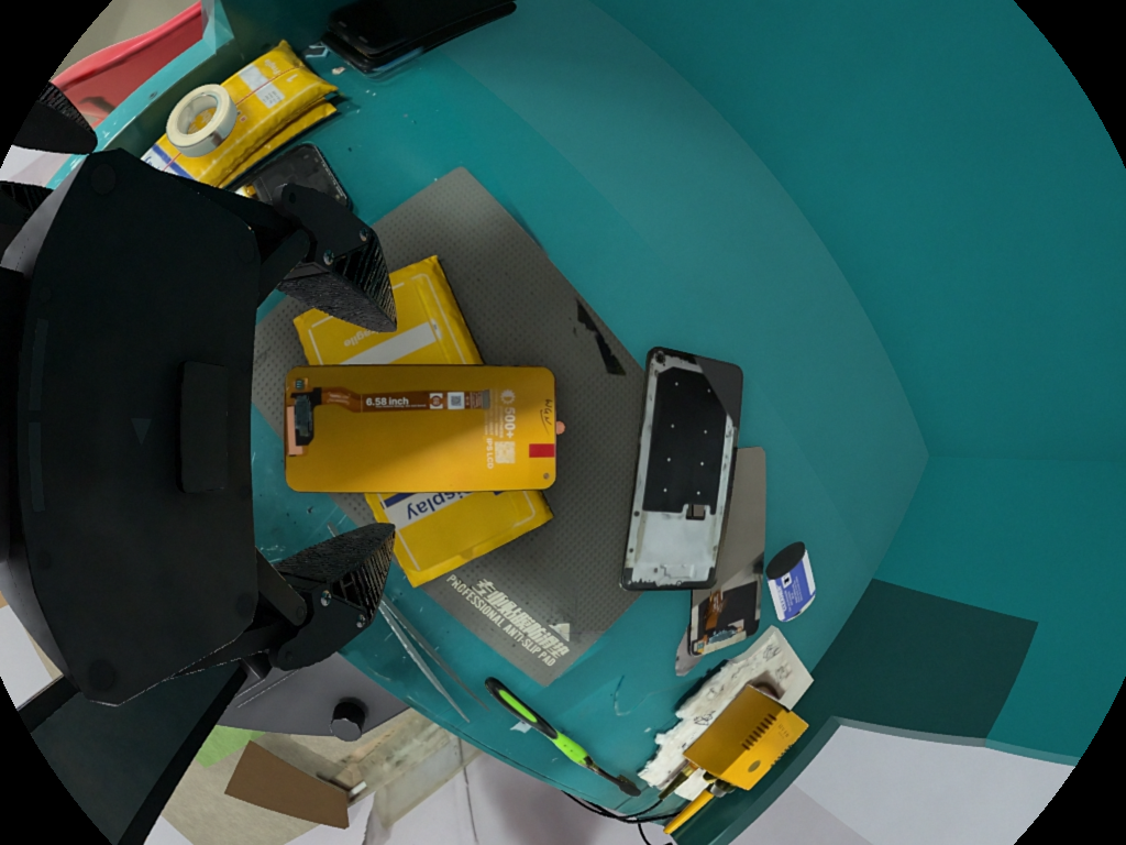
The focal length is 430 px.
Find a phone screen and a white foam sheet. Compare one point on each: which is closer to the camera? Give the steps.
Phone screen: at (329, 432), depth ≈ 21.0 cm
White foam sheet: at (765, 676), depth ≈ 29.7 cm
Comparison: 21.0 < 29.7
Closer to the camera: phone screen
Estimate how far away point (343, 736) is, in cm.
46.8
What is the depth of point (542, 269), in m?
0.254
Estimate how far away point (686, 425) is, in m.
0.274
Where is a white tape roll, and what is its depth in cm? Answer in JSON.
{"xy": [213, 98], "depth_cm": 14.9}
